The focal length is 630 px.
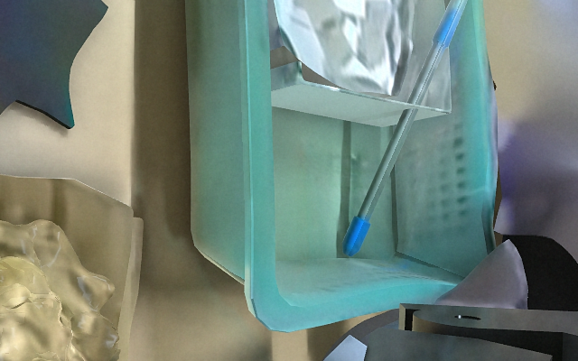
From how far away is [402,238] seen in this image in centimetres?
37.3

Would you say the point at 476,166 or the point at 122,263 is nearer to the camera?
the point at 122,263

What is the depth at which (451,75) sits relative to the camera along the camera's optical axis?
1.163ft

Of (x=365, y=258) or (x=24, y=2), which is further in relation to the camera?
(x=365, y=258)

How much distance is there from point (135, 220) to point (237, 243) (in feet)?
0.145

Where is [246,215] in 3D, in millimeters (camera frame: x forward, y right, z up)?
(230, -16, -13)

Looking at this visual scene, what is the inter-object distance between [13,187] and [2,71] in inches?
1.66

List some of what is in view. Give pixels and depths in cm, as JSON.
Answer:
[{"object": "blue tipped pen", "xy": [355, 232], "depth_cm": 33.1}]

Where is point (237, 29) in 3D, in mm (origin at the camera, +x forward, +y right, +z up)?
(253, -21, 61)

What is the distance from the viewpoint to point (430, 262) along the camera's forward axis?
14.05 inches

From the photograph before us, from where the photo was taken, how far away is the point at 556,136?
0.458 meters

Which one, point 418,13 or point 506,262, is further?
point 418,13

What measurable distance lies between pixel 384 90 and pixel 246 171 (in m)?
0.124

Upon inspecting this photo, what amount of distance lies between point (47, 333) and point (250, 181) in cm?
8.6

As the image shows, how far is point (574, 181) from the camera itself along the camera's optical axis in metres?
0.332

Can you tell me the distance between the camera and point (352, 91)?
289 millimetres

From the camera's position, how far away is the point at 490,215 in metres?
0.342

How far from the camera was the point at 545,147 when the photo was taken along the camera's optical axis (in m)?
0.424
